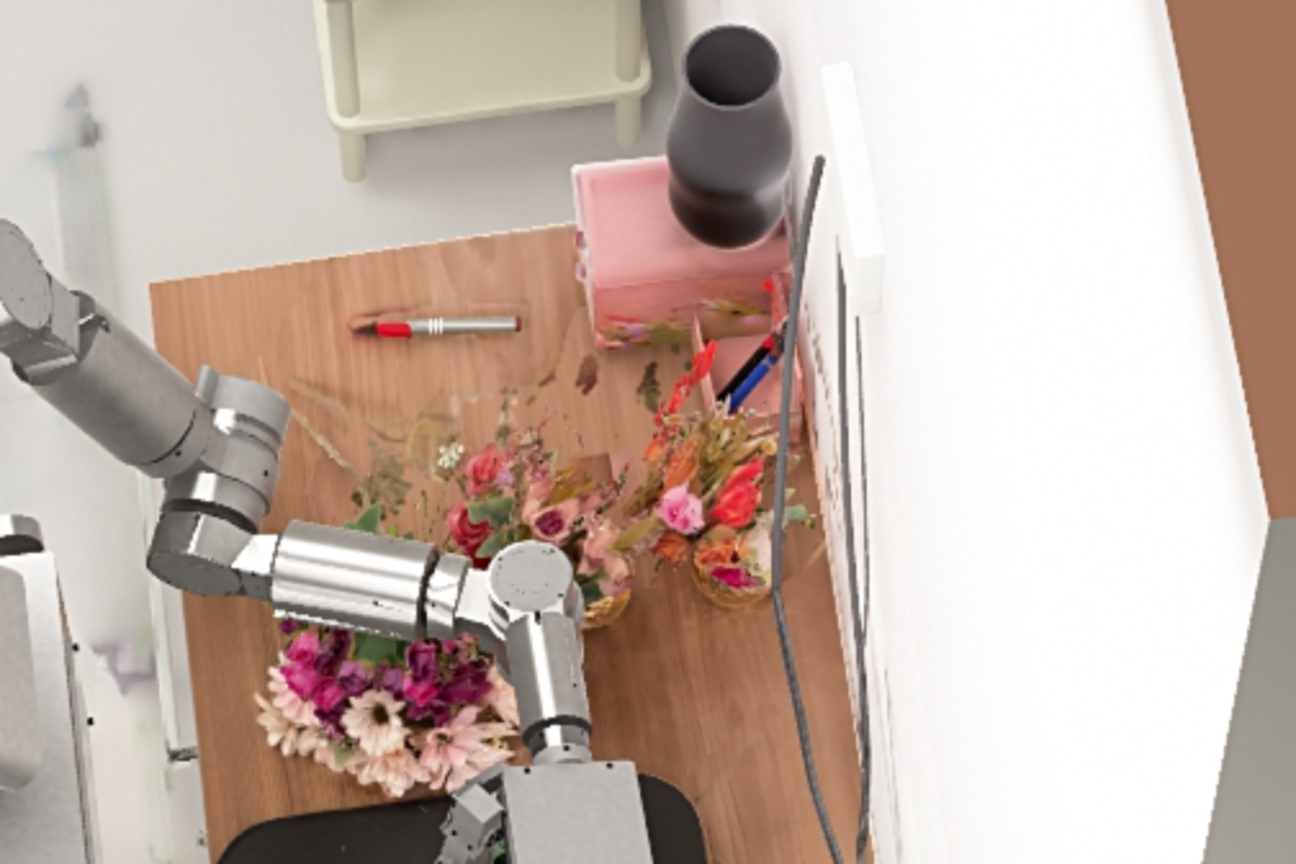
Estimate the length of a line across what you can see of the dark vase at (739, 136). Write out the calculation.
Real size ≈ 9.4 cm
Edge pixels: (666, 136), (791, 136)
Size in the image = 791 - 666 = 125 px
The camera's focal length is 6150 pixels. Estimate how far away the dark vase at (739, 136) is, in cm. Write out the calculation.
Depth = focal length × real size / size in the image = 6150 × 9.4 / 125 = 462.5 cm
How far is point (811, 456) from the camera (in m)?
4.801
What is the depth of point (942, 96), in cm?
361.7
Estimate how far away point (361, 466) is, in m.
4.818
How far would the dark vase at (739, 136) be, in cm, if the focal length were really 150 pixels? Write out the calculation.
Depth = focal length × real size / size in the image = 150 × 9.4 / 125 = 11.3 cm
